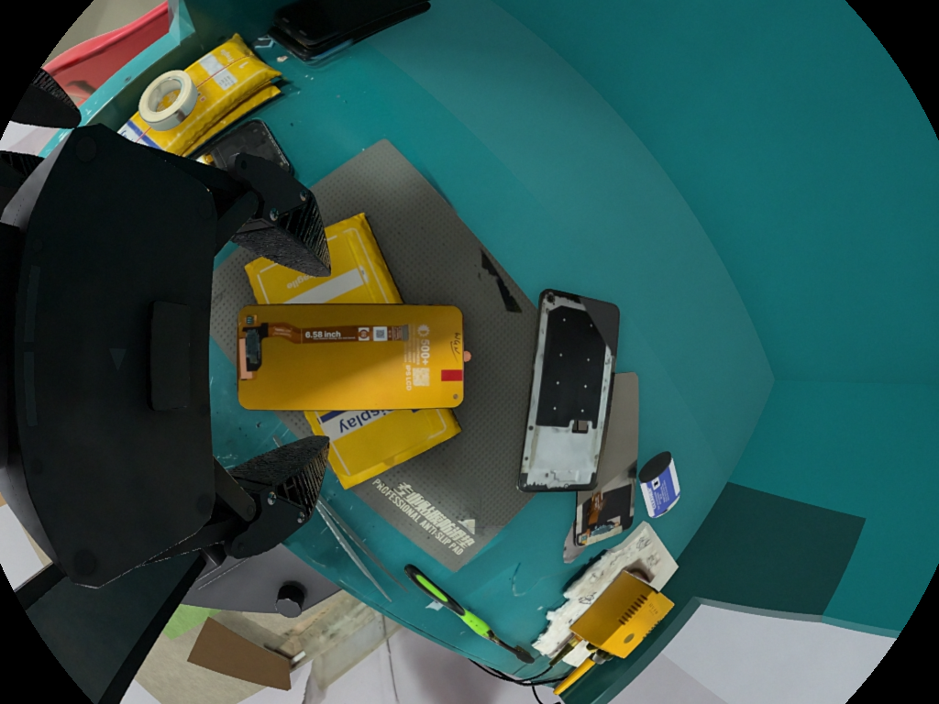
For a straight-on approach to the phone screen at pixel (x=274, y=360), shift the end effector 50 millimeters to the left and 3 millimeters down.
The approach depth from the fingertips to the spot at (x=571, y=478) is about 89 millimeters.
The sideways correction needed to align the end effector with the white foam sheet at pixel (x=638, y=563) is 250 millimeters to the right.
To center on the spot at (x=610, y=363), the arm must translate right.
